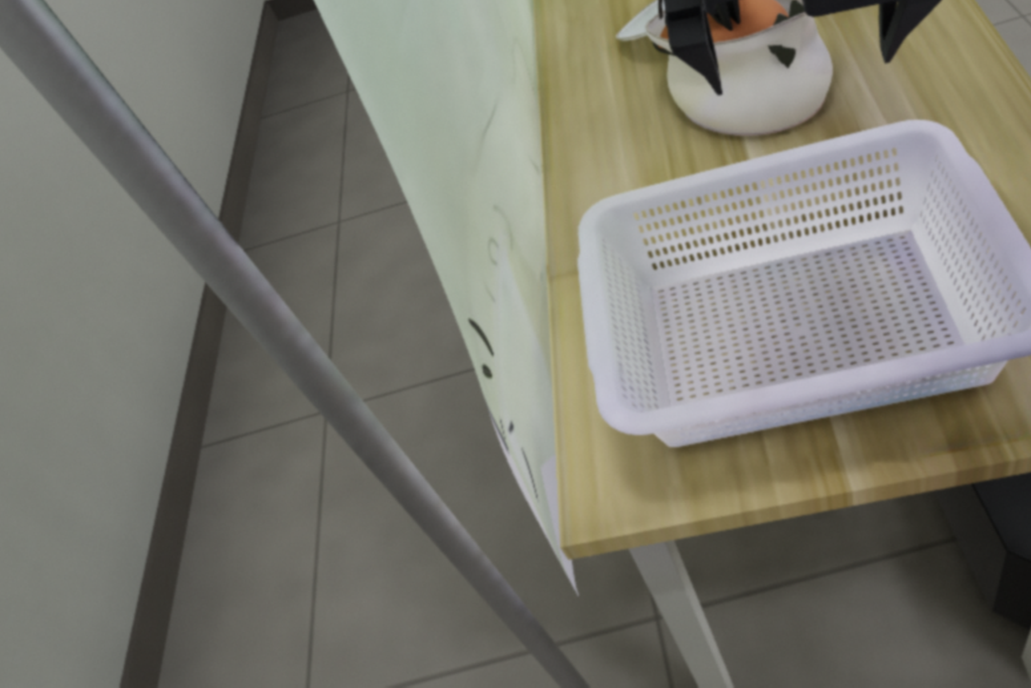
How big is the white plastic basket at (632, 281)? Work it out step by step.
Physical size ≈ 35.5 cm
Edges: (585, 332), (1022, 235)
Apparent size = √((1022 − 585)² + (332 − 235)²) = 448 px
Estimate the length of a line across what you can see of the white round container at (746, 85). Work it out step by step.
Physical size ≈ 17.5 cm
Edges: (679, 107), (831, 59)
Apparent size = √((831 − 679)² + (107 − 59)²) = 159 px
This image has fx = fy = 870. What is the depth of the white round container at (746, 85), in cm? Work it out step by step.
Depth = focal length × physical size ÷ apparent size = 870 × 17.5 ÷ 159 = 95.8 cm
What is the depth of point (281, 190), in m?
2.42
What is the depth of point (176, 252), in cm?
201.9
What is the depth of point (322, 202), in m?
2.34
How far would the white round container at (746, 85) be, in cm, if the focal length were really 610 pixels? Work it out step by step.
Depth = focal length × physical size ÷ apparent size = 610 × 17.5 ÷ 159 = 67.1 cm
